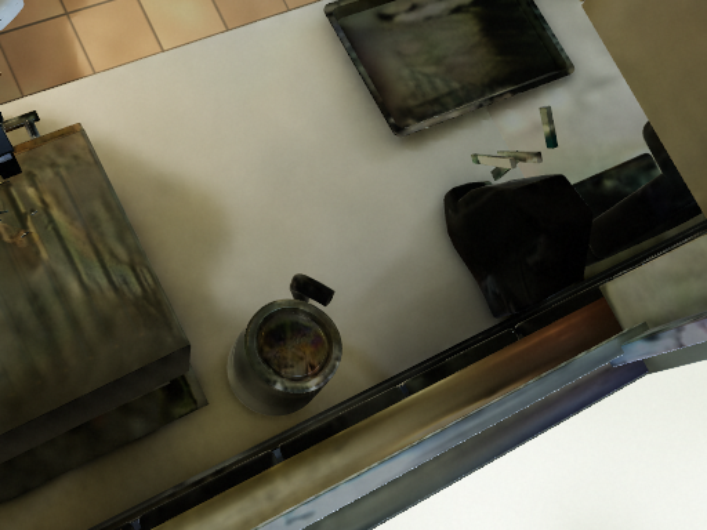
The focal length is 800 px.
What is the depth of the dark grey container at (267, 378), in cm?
102.4
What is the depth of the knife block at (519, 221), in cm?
115.8
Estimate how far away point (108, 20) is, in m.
2.306
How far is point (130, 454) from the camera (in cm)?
112.3
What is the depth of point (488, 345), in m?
0.924
